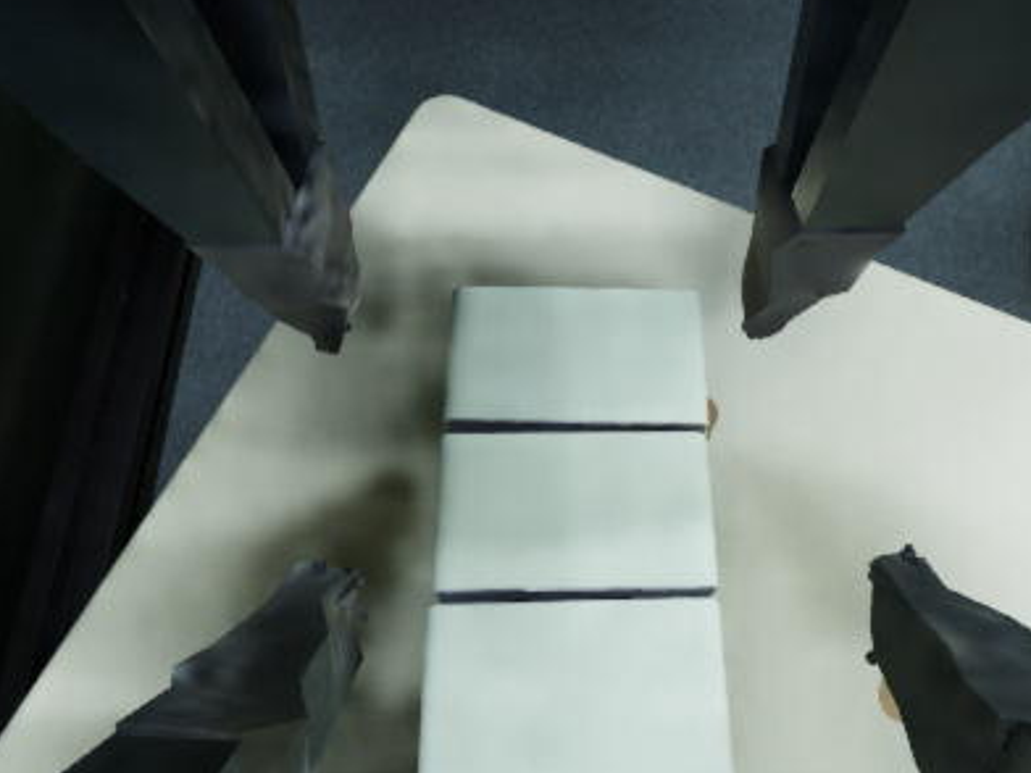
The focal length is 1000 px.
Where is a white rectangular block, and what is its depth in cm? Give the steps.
Pixel: (590, 708)
Opposite edges: (421, 701), (725, 693)
Span in the image = sqrt((725 - 421)^2 + (701 - 693)^2) = 304 px
Physical span ≈ 3.7 cm
Depth = focal length * physical span / span in the image = 1000 * 3.7 / 304 = 12.2 cm
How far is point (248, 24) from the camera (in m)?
0.131
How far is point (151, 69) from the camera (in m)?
0.101
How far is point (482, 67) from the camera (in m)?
0.349
